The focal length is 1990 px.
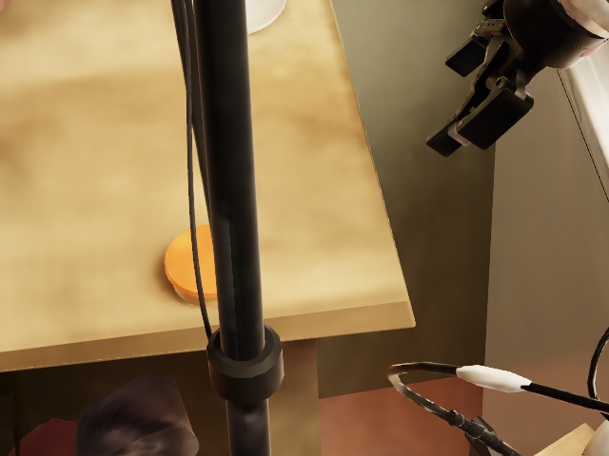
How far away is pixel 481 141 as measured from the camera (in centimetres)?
148.0

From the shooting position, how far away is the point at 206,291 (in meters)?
1.671

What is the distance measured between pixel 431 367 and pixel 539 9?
0.397 meters

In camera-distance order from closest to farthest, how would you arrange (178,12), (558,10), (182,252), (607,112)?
(558,10) → (178,12) → (182,252) → (607,112)

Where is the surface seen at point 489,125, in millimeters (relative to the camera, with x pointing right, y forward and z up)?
(137, 1470, 76)

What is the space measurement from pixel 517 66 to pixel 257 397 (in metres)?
0.322

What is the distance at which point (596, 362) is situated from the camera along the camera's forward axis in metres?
1.083

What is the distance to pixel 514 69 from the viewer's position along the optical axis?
1470 millimetres

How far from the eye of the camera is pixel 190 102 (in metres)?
1.524

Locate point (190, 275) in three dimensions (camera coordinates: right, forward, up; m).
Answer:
(-0.096, 1.683, -0.040)

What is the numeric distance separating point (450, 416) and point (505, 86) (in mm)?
248

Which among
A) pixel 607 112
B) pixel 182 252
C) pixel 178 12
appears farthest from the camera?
pixel 607 112

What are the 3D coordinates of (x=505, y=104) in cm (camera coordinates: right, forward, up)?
(14.7, 145.4, 9.1)

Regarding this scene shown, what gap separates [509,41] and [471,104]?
0.055 metres

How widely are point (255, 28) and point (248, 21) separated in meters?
0.030

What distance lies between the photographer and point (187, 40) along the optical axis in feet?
5.150

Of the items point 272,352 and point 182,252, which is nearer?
point 272,352

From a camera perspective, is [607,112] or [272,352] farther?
[607,112]

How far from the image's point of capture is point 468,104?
4.900 ft

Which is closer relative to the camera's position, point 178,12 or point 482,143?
point 482,143

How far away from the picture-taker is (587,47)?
1.454 metres

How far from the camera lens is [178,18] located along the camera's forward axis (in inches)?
62.57

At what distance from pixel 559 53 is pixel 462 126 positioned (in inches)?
3.52
